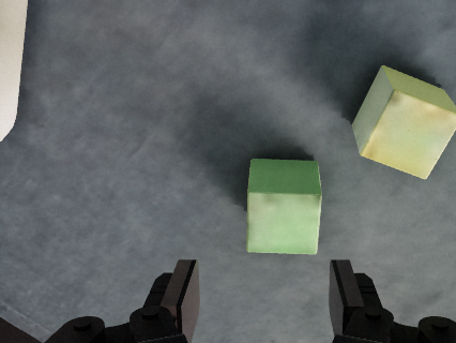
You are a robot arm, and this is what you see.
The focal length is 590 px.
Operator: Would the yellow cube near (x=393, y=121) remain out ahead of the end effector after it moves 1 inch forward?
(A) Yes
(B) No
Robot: A
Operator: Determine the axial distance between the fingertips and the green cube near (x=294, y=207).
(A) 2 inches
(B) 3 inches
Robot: B
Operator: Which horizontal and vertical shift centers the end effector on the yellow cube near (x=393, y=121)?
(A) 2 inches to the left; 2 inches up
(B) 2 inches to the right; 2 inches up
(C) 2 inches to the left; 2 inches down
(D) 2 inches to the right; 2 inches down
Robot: B
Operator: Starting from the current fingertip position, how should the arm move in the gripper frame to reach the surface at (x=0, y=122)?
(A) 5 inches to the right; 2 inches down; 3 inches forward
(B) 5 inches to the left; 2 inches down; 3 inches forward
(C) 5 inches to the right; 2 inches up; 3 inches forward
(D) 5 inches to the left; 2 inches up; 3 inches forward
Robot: D
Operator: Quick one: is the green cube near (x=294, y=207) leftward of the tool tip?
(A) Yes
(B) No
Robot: B
